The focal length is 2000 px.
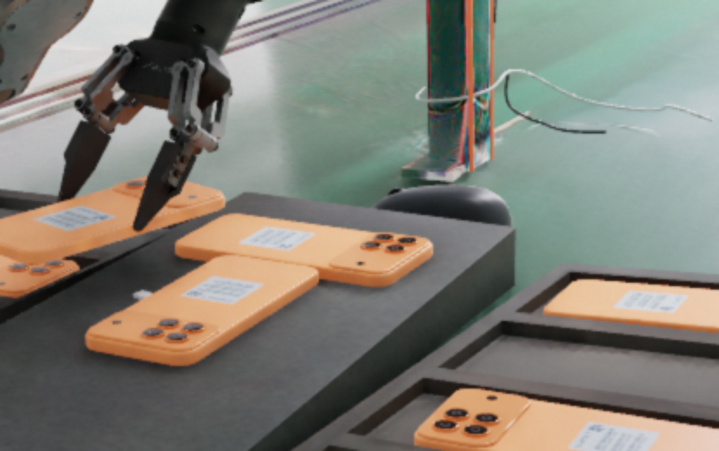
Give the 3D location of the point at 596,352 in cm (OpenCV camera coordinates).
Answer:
(14.3, 7.6, 122.2)

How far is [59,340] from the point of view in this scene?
3.929 feet

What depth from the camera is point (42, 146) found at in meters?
1.771

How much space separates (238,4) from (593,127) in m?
0.598

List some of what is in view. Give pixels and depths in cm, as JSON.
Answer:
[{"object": "phone", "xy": [361, 266], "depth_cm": 127.8}]

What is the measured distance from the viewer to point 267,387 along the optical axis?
1121 mm

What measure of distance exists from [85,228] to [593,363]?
0.327m

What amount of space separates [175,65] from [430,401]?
0.293 metres

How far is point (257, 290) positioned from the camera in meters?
1.245

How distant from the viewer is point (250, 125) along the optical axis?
1845 mm

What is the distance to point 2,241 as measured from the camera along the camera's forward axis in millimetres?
1239

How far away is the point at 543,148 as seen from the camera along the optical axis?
5.775ft

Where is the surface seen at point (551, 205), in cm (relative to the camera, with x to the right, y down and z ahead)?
(15.1, -1.6, 158.4)

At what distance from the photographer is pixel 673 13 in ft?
7.837
